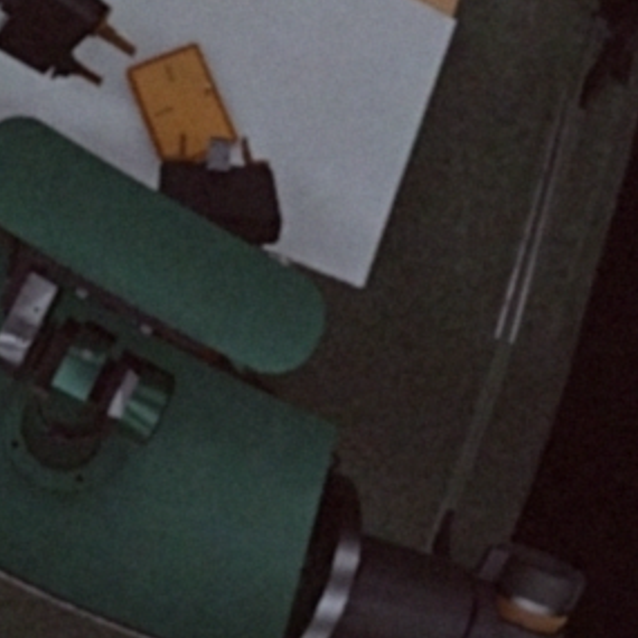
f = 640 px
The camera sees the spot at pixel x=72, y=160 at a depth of 23 centimetres.
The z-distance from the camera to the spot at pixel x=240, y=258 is 25 centimetres.
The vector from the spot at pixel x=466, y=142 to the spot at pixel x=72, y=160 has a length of 160 centimetres.
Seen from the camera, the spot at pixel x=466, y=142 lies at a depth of 169 centimetres.
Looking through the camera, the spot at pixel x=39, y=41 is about 68 centimetres away.
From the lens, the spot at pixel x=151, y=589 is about 33 centimetres away.
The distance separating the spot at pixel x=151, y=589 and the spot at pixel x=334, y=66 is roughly 85 centimetres.
